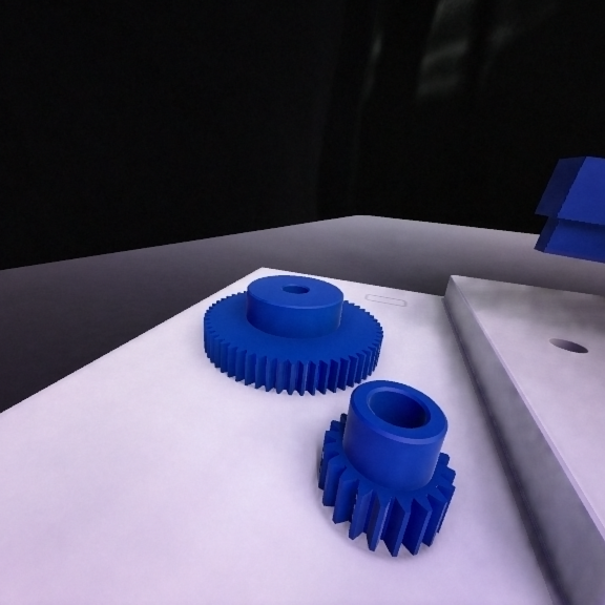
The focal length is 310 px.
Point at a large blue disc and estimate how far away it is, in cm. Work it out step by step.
Position in the image: (285, 321)
Endpoints: (203, 326), (381, 343)
Span in pixels = √((381 − 203)² + (343 − 326)²) = 179 px
Physical span ≈ 5.6 cm
Depth = focal length × physical span ÷ span in pixels = 310 × 5.6 ÷ 179 = 9.7 cm
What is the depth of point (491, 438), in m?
0.075
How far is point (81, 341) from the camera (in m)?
0.116
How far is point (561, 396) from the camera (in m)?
0.069
